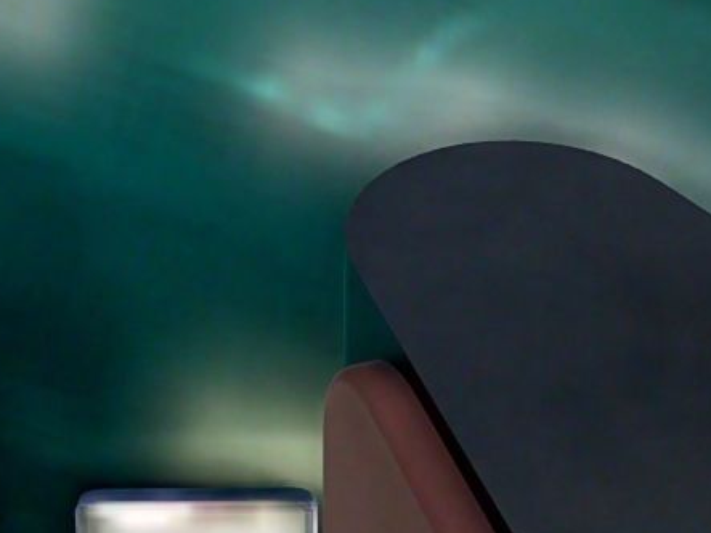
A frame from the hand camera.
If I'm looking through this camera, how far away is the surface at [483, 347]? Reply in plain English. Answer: Close to 72 millimeters.
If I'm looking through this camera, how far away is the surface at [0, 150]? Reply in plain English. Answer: Close to 106 millimeters.
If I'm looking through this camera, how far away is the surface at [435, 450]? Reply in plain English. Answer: Close to 68 millimeters.
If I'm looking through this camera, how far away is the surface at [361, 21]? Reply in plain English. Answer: Close to 107 millimeters.
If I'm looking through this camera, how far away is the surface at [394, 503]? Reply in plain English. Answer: Close to 70 millimeters.
